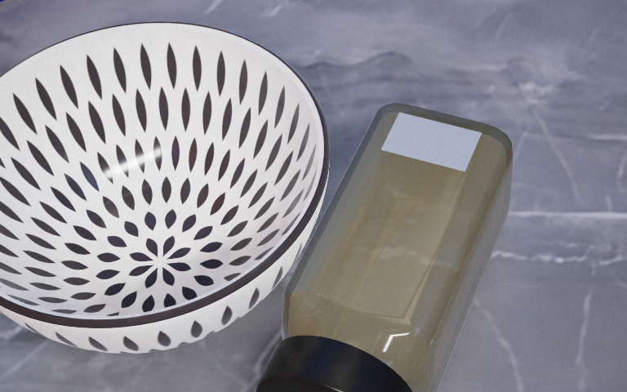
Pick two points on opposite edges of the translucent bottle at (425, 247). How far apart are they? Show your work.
True span ~ 5.3 cm
Opposite edges: (326, 208), (484, 271)
Span in pixels = sqrt((484 - 326)**2 + (271 - 208)**2) = 170 px
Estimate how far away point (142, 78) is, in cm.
39.3
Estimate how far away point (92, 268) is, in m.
0.385
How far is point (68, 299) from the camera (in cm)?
37.1
